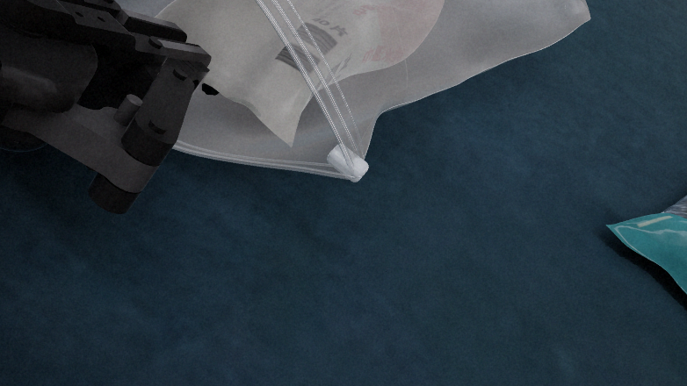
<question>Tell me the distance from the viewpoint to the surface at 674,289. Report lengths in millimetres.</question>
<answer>338 millimeters.</answer>
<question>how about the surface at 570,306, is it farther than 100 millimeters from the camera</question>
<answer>Yes.</answer>
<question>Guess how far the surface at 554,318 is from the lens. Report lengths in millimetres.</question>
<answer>289 millimeters.</answer>
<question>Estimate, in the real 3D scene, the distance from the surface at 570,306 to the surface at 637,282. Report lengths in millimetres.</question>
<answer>54 millimeters.</answer>
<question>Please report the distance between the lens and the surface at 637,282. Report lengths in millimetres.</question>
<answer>328 millimeters.</answer>
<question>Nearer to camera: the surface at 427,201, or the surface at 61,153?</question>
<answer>The surface at 61,153.</answer>
